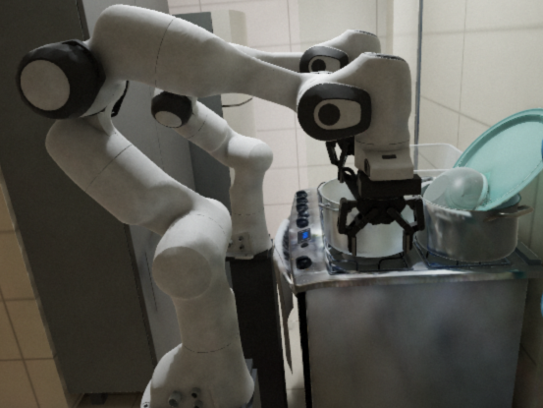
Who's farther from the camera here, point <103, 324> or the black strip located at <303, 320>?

point <103, 324>

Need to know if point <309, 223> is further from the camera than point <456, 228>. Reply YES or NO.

YES

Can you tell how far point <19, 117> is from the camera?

155.6cm

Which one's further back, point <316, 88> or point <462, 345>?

point <462, 345>

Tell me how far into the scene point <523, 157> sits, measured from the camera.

106.0cm

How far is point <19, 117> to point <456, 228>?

149.4cm

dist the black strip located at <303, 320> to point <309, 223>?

41.0cm

